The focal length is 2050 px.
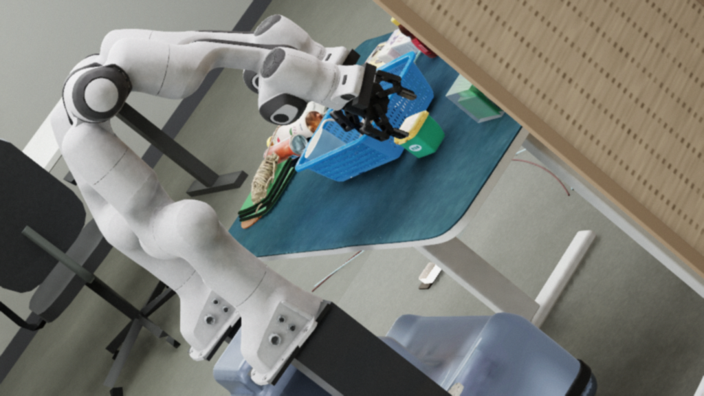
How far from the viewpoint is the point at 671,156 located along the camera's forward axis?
12.035 feet

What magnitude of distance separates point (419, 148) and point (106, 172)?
0.675m

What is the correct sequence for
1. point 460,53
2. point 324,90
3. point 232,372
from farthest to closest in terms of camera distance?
point 232,372 > point 324,90 > point 460,53

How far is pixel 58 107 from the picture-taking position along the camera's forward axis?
4.599 m

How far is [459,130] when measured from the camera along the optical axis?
429.7 centimetres

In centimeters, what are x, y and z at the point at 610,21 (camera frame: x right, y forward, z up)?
(46.1, 366.5, 31.5)

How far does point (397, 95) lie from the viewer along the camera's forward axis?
4692 mm

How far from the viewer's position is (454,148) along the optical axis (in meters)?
4.245

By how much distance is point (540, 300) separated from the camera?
5.398 metres

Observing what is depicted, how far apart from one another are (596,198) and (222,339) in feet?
3.144

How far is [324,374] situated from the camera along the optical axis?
13.954 ft

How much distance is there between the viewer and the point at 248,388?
4.429 m

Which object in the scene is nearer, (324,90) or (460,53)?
(460,53)

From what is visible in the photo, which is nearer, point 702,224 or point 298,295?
point 702,224

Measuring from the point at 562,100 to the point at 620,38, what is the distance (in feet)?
0.612

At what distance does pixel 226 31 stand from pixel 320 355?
81.1 centimetres

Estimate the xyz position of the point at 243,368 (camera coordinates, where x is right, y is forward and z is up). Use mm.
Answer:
(-233, 4416, -366)
